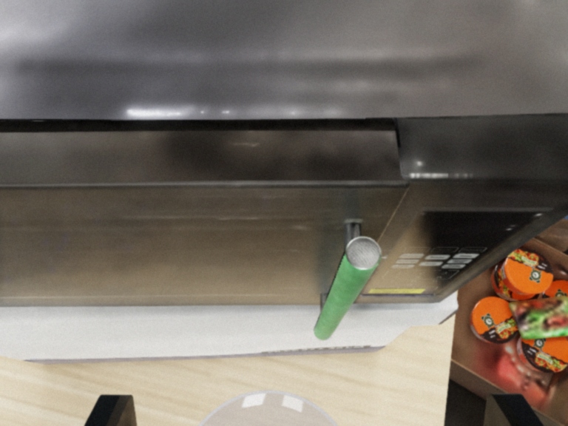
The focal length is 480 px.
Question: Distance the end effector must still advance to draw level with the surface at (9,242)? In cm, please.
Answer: I'd say 11.8cm.

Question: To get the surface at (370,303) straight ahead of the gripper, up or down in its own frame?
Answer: Shift down.

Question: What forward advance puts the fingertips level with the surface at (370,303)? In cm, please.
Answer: That'd be 25.9cm.

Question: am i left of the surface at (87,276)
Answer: No

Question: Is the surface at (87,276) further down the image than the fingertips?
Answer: No.

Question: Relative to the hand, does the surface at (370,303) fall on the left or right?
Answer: Should be right.

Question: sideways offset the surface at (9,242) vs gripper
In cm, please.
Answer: Roughly 14.7cm to the left.

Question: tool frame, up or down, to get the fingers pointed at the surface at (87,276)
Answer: Move the gripper down.

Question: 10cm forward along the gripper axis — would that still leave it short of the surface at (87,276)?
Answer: Yes

